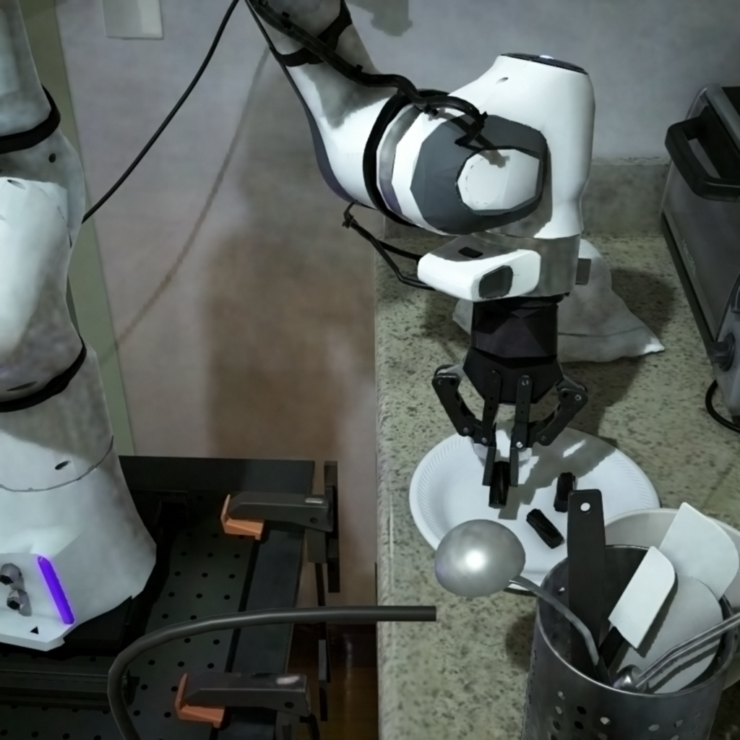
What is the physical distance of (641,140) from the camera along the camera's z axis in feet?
4.415

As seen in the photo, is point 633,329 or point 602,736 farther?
point 633,329

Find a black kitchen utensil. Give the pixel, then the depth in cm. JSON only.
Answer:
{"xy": [583, 564], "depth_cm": 68.6}

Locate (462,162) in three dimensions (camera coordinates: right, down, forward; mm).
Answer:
(64, -144, 758)

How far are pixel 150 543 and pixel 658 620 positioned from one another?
1.549 feet

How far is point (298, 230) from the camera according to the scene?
4.660 feet

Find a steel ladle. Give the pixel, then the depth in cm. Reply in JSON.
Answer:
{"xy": [488, 546], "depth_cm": 66.5}

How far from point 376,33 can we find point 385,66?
1.59 inches

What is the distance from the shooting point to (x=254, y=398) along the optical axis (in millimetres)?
1583

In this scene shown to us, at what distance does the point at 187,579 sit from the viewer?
3.298ft

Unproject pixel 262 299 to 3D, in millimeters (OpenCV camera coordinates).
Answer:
(-145, -95, 1483)

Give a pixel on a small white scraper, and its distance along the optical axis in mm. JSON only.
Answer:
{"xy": [658, 575], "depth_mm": 681}

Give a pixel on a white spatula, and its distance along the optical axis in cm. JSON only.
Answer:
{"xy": [686, 546], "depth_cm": 66.7}

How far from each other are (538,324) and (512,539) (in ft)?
0.814

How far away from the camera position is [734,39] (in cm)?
127.1

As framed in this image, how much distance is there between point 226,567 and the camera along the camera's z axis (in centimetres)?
101.6

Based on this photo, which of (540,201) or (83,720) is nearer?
(540,201)

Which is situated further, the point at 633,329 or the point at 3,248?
the point at 633,329

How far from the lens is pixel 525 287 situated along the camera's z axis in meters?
0.845

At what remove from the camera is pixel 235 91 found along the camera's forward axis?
4.296 ft

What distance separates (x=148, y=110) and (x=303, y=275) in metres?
0.294
